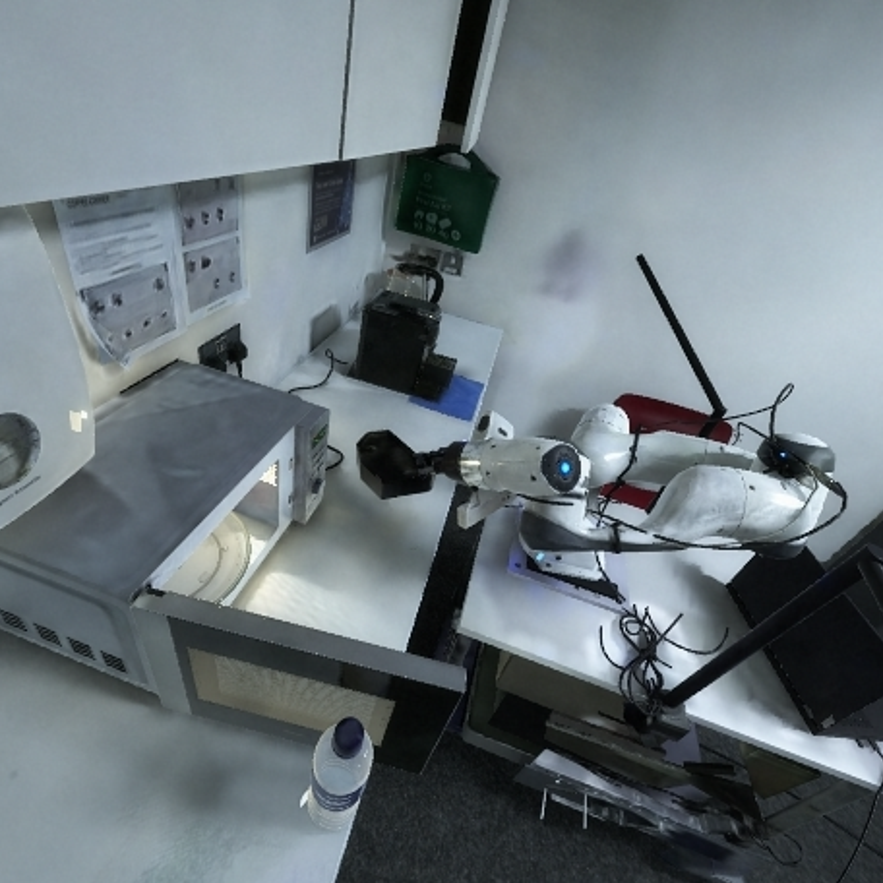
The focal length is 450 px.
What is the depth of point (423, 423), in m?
1.290
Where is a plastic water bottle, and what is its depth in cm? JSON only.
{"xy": [341, 802], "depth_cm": 47.6}
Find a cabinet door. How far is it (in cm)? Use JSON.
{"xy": [397, 33], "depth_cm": 67.9}
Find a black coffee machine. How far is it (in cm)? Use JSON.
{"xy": [384, 351], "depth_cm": 132.3}
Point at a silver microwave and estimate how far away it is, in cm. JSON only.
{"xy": [177, 428], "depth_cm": 69.9}
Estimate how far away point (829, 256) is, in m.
1.554
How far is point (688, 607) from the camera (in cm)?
113.2
